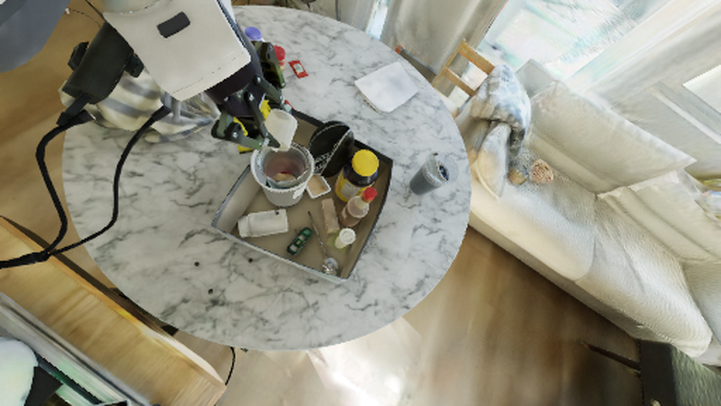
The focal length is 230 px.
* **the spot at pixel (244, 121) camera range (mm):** 298
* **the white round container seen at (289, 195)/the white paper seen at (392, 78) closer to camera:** white round container
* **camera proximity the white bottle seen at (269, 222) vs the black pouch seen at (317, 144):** white bottle
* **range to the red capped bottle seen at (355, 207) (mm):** 489
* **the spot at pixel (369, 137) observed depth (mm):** 703
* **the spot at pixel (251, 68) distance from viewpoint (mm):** 231
